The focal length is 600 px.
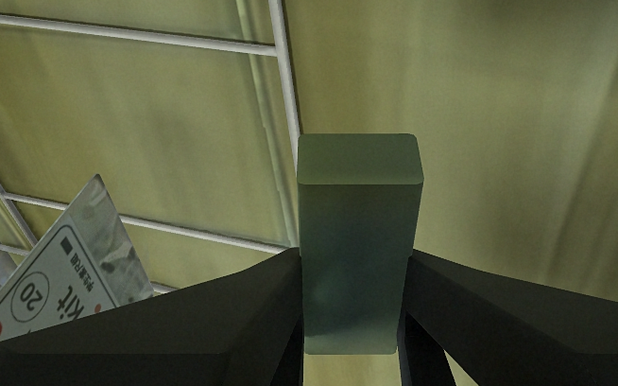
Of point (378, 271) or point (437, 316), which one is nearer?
point (437, 316)

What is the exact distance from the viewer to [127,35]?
242 millimetres

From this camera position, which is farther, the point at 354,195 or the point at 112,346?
the point at 354,195

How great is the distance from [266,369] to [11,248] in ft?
1.356

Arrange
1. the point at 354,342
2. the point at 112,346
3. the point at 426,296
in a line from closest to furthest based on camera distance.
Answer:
the point at 112,346 → the point at 426,296 → the point at 354,342

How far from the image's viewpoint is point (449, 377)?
9.9cm

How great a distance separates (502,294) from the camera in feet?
0.211

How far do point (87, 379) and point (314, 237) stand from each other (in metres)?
0.059

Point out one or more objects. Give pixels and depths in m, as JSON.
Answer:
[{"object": "green eraser", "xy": [373, 210], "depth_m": 0.092}]

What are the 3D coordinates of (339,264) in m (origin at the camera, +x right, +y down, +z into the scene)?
(0.005, 0.012, 0.101)

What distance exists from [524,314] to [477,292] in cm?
1.1

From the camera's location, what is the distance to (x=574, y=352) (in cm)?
4.2

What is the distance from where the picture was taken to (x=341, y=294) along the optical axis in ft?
0.351

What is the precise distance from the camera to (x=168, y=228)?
33.4 centimetres

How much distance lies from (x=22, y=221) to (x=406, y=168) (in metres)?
0.358

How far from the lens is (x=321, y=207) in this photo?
9.2cm

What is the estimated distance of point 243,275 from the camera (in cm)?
7.8

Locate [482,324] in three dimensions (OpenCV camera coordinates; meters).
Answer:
(0.018, 0.014, 0.062)
